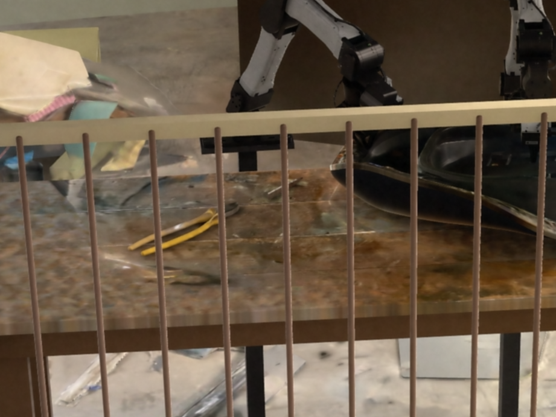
The distance separating the spot at pixel (462,218) and the pliers at pixel (203,218) is roughly 0.55 m.
Looking through the camera, the pliers at pixel (203,218) is about 4.26 m away.
The distance between the lens and the spot at pixel (253,97) is 4.48 m.
In the real scene, the spot at pixel (189,411) and the spot at pixel (386,166) are separated by 1.21 m, point to point.
The range from the camera to the spot at pixel (189,411) is 5.10 m.
Taking depth into account, the spot at pixel (532,79) and the spot at pixel (253,97) are 0.68 m apart.
The spot at pixel (281,40) and the spot at pixel (165,234) are 0.50 m apart.
The distance from the camera to the spot at pixel (462,218) is 4.10 m.
